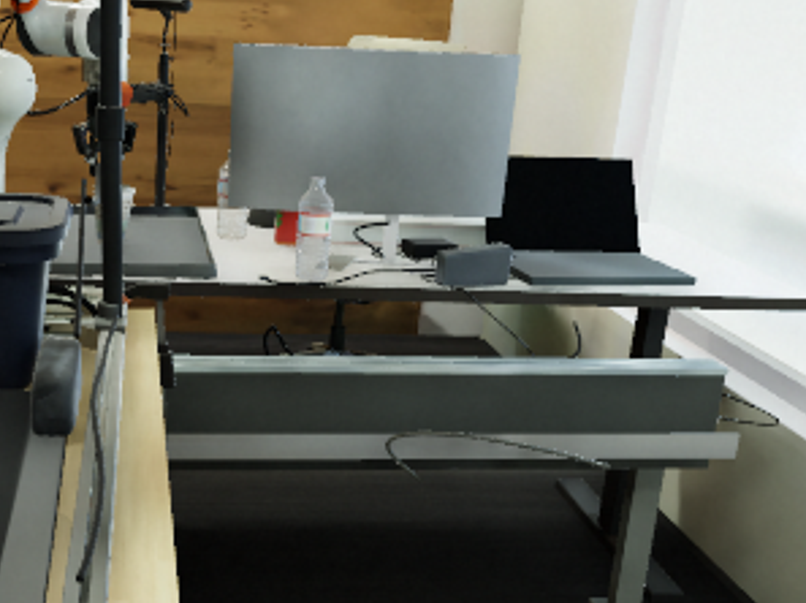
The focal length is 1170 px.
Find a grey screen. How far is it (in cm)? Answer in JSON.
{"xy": [403, 104], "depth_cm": 233.3}
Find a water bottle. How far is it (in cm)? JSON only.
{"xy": [318, 213], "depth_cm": 223.4}
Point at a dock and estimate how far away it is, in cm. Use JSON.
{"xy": [465, 259], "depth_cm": 228.3}
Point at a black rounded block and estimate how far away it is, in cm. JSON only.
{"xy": [47, 384], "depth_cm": 141.1}
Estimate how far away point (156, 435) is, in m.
1.488
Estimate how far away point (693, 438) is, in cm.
225.8
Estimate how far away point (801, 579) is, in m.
2.534
